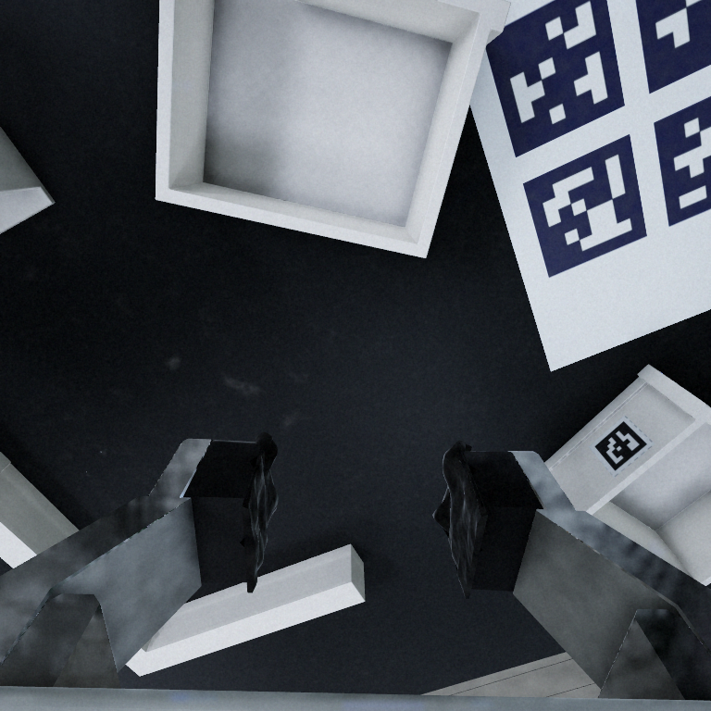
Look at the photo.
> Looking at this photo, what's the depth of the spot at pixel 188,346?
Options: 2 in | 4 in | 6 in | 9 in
9 in
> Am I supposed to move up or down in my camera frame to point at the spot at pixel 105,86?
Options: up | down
up
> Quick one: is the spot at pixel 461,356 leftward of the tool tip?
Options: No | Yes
No
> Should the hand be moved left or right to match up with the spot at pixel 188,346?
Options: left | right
left
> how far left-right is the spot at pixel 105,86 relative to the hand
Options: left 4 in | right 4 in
left 4 in
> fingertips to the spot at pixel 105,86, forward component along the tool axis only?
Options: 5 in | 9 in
5 in
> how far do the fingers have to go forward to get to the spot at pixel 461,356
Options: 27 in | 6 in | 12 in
6 in
